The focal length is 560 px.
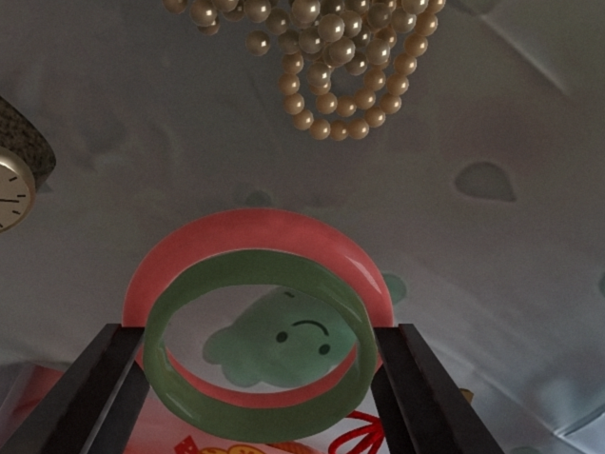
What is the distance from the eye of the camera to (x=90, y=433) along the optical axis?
113 mm

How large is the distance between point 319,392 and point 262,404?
21 millimetres

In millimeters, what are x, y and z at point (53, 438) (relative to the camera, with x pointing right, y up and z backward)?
(-51, -43, -111)

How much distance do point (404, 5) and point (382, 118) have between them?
37 millimetres

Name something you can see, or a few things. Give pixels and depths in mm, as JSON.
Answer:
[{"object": "green bangle", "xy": [168, 380], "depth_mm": 170}, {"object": "red cord knot charm", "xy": [378, 435], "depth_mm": 197}]

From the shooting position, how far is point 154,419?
202 millimetres

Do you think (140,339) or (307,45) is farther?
(140,339)

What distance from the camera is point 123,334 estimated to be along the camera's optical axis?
15.7 cm

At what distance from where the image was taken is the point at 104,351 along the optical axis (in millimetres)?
146

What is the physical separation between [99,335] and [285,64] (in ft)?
0.295

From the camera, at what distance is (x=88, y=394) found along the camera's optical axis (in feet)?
0.416

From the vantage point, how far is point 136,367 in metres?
0.163

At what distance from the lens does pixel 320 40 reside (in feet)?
0.368

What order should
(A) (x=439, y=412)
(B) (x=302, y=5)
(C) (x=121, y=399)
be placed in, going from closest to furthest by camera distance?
(B) (x=302, y=5), (A) (x=439, y=412), (C) (x=121, y=399)

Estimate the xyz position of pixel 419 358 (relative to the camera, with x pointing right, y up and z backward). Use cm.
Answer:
(3.0, -3.4, -14.5)

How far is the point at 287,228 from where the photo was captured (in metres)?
0.153

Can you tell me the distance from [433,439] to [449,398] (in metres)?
0.015

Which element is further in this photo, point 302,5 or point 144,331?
point 144,331
